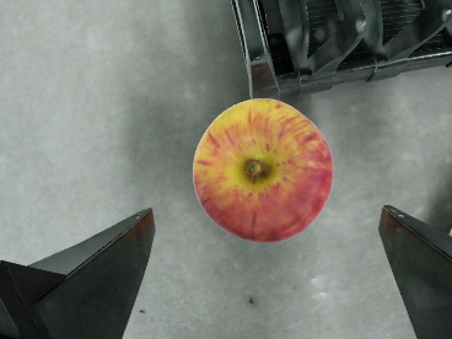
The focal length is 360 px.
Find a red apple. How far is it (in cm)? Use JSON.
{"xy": [285, 173], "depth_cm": 15.3}
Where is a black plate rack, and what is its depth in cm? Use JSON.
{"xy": [319, 26], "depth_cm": 21.5}
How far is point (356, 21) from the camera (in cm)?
14.8
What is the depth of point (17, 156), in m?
0.21
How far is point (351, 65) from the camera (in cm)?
20.0
